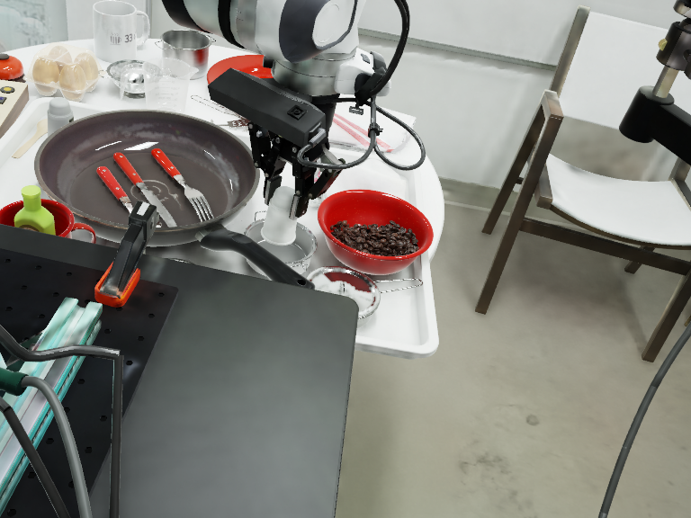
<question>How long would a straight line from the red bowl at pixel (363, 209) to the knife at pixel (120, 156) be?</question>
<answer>38 centimetres.</answer>
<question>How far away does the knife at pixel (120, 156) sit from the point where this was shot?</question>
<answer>102 centimetres.</answer>
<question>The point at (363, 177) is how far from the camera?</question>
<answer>104 centimetres.</answer>
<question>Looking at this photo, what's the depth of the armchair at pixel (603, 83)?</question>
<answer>209 centimetres.</answer>
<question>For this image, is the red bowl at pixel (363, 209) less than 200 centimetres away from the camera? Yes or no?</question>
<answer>Yes.</answer>
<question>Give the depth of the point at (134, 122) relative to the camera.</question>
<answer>106 centimetres.</answer>
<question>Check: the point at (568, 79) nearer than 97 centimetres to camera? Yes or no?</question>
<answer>No.</answer>
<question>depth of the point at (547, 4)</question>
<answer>208 centimetres.</answer>
